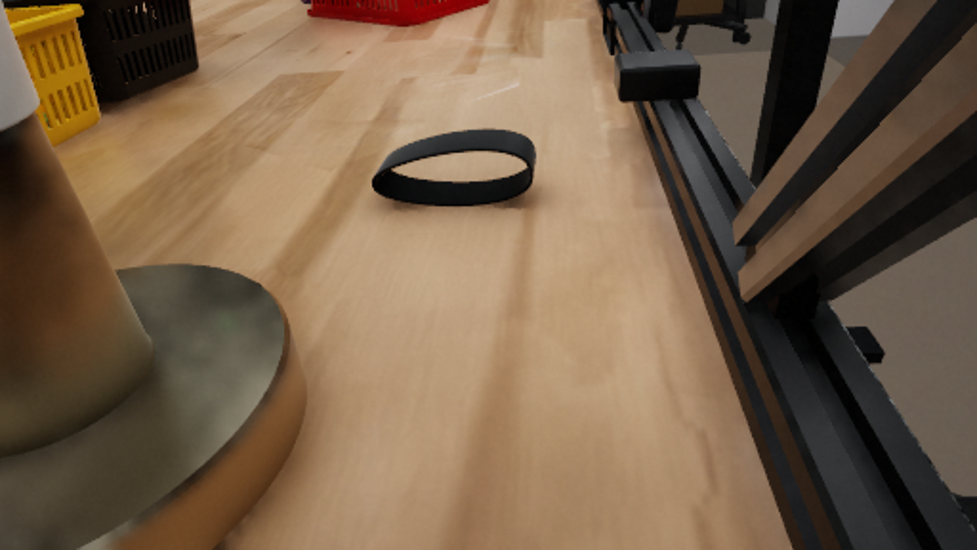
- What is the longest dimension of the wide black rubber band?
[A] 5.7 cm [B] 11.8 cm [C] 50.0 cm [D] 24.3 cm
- A
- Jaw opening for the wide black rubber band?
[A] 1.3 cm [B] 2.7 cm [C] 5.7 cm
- B
